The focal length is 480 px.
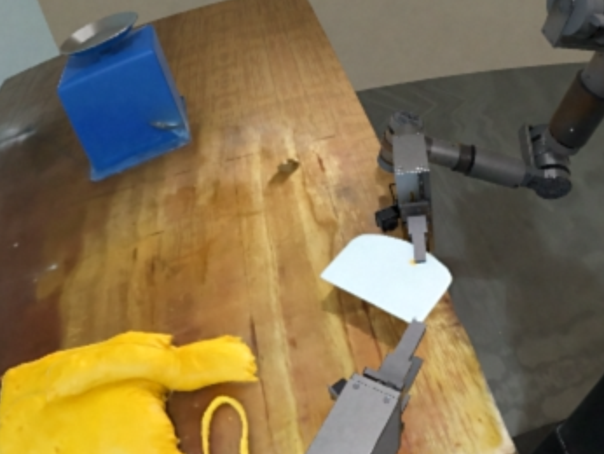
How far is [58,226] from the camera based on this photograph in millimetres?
1023

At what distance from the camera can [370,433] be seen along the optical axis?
0.328 m

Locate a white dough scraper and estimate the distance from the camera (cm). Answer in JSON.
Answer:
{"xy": [405, 295], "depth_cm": 53.8}

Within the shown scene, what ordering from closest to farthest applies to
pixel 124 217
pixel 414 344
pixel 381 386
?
1. pixel 381 386
2. pixel 414 344
3. pixel 124 217

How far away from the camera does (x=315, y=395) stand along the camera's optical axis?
2.119 ft

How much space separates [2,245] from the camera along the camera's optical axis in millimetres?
1027

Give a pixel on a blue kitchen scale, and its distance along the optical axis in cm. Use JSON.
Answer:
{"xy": [137, 89], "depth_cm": 100.4}

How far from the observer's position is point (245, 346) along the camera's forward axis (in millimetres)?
708

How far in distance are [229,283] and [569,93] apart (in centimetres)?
66.8

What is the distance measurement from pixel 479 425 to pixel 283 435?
0.882 feet

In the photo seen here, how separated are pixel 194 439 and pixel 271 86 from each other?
3.027 feet

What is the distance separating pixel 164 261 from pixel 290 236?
9.60 inches

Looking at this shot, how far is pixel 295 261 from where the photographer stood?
82.1cm

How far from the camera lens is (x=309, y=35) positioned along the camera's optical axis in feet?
4.761

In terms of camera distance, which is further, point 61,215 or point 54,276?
point 61,215

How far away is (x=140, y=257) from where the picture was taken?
89.8cm

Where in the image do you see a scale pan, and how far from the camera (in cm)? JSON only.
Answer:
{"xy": [93, 35], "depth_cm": 102.8}

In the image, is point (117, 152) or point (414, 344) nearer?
point (414, 344)

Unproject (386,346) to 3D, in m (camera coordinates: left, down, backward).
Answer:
(-0.123, 0.176, -0.678)

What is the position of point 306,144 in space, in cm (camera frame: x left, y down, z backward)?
(-0.8, -18.3, -104.5)
